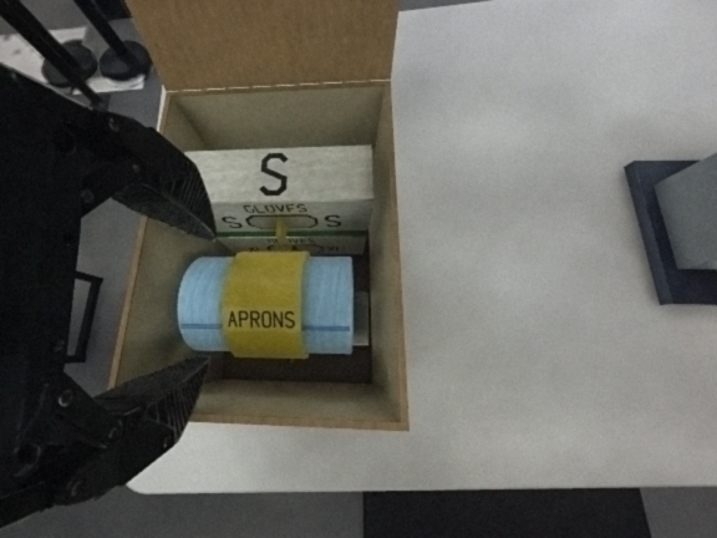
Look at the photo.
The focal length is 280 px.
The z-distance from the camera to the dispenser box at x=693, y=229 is 32 cm.
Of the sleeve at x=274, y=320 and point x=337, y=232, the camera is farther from point x=337, y=232.
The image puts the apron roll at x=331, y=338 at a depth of 17 cm.
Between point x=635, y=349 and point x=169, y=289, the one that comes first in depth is point x=169, y=289.
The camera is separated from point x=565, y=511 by 70 cm.
